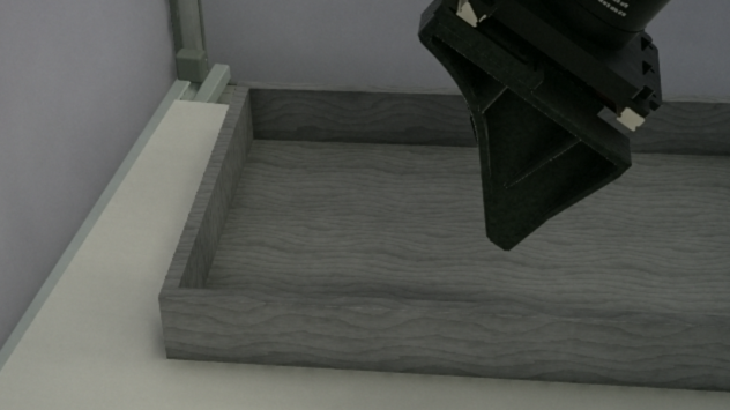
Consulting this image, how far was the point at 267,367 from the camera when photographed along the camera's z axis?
0.726 metres

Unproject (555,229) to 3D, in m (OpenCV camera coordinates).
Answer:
(0.101, 0.013, 0.805)

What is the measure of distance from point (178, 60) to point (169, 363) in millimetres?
298

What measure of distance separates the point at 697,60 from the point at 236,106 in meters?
0.289

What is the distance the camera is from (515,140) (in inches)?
24.30

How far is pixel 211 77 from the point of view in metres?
0.984

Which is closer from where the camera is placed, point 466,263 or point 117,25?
point 466,263

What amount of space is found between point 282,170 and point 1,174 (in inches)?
6.78

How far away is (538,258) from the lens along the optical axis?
78.5 cm

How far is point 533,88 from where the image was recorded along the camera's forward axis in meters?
0.583

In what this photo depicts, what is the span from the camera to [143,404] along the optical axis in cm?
70.7

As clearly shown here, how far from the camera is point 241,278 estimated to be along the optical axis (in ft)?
2.552

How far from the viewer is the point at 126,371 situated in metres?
0.727

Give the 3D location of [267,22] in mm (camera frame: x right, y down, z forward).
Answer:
(-63, -119, 978)

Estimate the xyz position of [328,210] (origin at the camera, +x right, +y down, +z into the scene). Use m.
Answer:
(-0.020, 0.003, 0.826)

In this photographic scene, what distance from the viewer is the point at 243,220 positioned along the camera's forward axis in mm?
821

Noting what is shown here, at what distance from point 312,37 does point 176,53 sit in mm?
90

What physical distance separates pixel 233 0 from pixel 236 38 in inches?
1.11

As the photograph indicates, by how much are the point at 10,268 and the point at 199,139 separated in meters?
0.165
